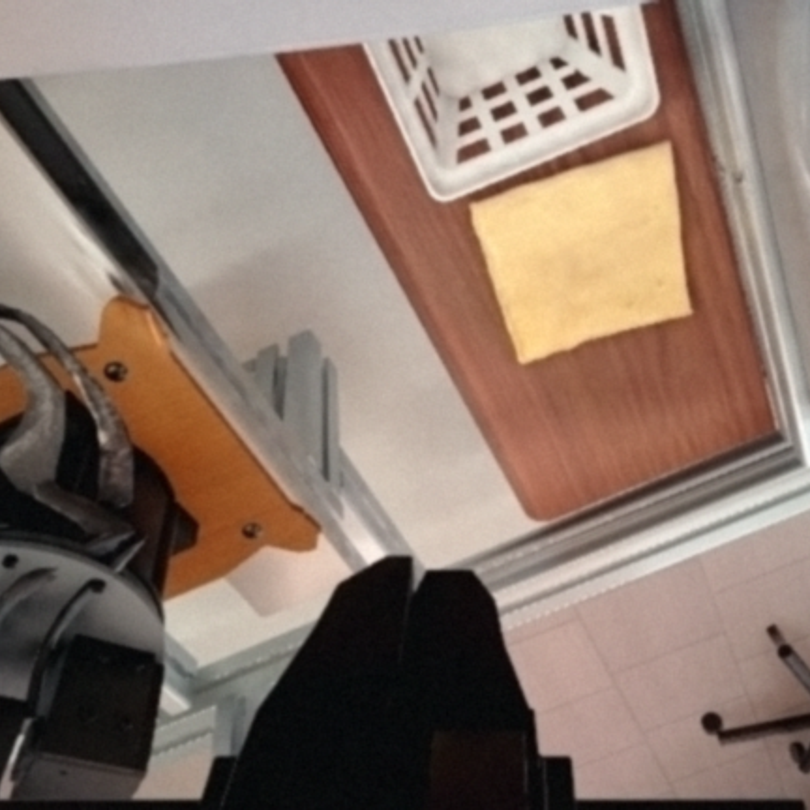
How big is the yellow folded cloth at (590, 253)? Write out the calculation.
Real size ≈ 10.1 cm
Opposite edges: (493, 283), (680, 226)
Size in pixels = √((680 - 493)² + (283 - 226)²) = 195 px
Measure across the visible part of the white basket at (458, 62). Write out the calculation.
Real size ≈ 10.6 cm
Opposite edges: (397, 123), (654, 68)
Size in pixels = √((654 - 397)² + (123 - 68)²) = 263 px
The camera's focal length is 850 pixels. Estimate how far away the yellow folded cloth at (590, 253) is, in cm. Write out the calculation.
Distance from the camera = focal length × real size / size in pixels = 850 × 10.1 / 195 = 44.0 cm
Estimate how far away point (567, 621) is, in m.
2.001
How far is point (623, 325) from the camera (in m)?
0.477
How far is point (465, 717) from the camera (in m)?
0.105
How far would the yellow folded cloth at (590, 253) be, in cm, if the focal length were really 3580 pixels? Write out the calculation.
Distance from the camera = focal length × real size / size in pixels = 3580 × 10.1 / 195 = 185.4 cm
